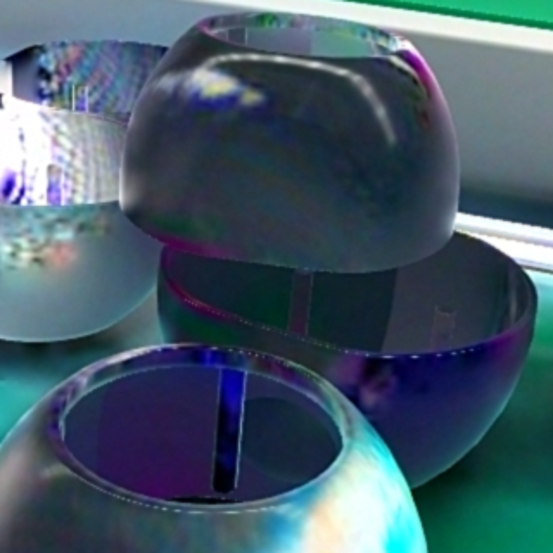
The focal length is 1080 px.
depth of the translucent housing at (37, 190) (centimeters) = 29.0
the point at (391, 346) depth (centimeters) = 24.1
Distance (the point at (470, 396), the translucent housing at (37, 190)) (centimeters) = 14.9
